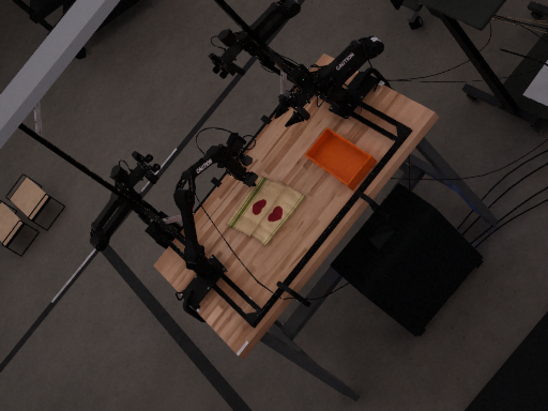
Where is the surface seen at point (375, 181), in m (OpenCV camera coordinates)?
(0.397, -0.095, 3.758)

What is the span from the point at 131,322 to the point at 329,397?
1534mm

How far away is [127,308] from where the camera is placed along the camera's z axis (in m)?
5.578

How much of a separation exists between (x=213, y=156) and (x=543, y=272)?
58.64 inches

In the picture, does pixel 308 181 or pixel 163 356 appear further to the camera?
pixel 163 356

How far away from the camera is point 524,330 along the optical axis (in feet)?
13.152

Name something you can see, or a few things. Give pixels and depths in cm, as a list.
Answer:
- tea towel (260, 208): 405.0 cm
- box (350, 172): 385.3 cm
- black case (436, 258): 410.4 cm

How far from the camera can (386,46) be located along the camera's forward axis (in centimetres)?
536.0

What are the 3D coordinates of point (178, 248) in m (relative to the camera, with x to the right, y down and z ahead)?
(-0.423, 0.191, 4.227)

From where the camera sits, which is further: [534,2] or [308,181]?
[534,2]

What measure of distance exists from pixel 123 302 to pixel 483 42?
251.6 cm

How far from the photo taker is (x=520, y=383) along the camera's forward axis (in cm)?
389.1

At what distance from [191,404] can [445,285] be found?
1.530 metres

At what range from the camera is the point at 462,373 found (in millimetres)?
4083

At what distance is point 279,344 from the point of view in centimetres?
389.4

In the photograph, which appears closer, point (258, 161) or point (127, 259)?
point (258, 161)

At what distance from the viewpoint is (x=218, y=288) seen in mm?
3954

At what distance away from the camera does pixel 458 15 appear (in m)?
3.731
